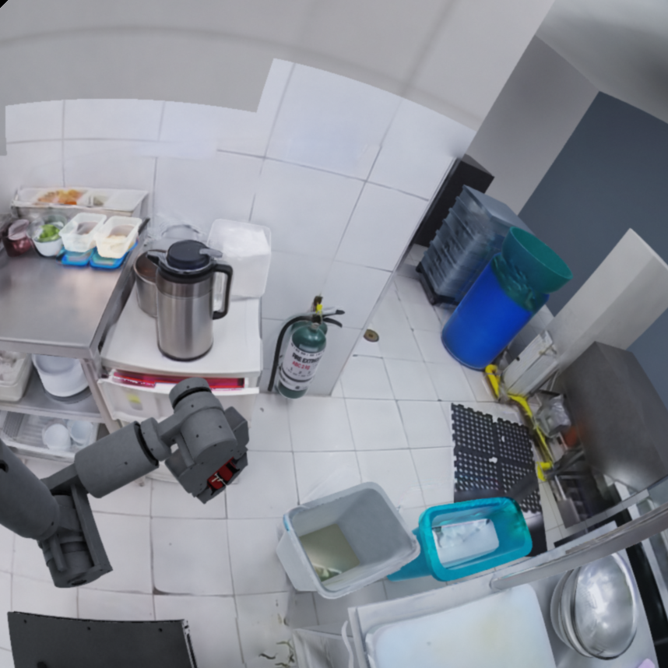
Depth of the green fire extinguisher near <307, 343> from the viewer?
It's 127.3 cm away.
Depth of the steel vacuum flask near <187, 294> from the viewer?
It's 68.1 cm away.
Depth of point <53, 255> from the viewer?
It's 70.0 cm away.
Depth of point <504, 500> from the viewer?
It's 110.9 cm away.
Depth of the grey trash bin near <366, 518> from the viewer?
It's 105.9 cm away.
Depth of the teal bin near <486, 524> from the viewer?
It's 111.3 cm away.
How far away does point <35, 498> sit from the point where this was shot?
Close to 24.4 cm.
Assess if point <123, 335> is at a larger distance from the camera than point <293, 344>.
No.
